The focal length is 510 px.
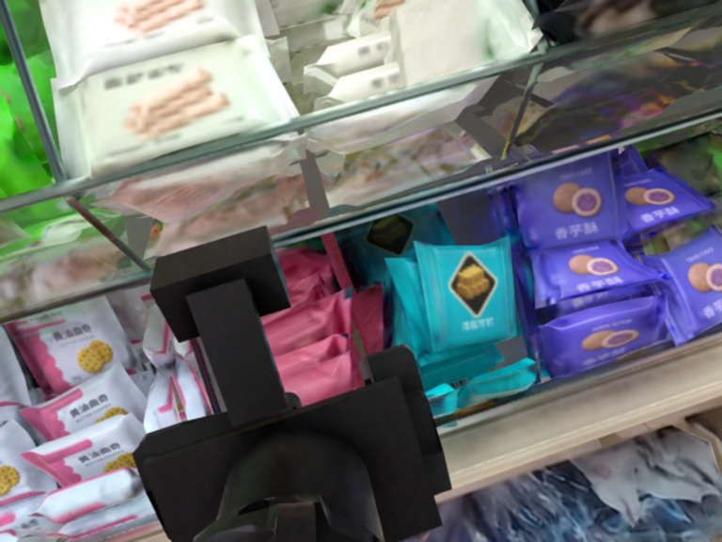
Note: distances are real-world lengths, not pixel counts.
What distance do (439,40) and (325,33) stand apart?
0.311 feet

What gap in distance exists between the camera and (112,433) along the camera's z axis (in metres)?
0.32

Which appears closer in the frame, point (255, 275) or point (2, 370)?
point (255, 275)

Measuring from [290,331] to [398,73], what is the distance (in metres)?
0.17

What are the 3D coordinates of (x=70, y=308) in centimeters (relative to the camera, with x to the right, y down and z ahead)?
(-19.1, 2.4, 33.5)

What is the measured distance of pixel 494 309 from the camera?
1.002ft

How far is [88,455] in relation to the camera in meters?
0.32

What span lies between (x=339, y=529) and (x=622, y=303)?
25.8 cm

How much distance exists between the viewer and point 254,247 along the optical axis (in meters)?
0.18

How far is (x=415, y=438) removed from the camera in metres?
0.20

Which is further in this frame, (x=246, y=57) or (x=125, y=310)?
(x=125, y=310)

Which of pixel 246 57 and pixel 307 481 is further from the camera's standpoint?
pixel 246 57

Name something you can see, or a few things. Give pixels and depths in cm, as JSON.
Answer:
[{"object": "snack packet", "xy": [209, 87], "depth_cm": 20.6}, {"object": "teal wafer packet", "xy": [475, 299], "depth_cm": 30.4}, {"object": "purple cake packet", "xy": [607, 325], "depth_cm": 31.5}]

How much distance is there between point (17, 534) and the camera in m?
0.30

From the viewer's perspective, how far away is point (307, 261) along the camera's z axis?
1.182 ft

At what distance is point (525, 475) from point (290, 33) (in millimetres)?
437

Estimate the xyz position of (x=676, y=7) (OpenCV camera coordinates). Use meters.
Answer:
(0.133, -0.111, 0.215)

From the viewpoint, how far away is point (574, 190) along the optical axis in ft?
1.06
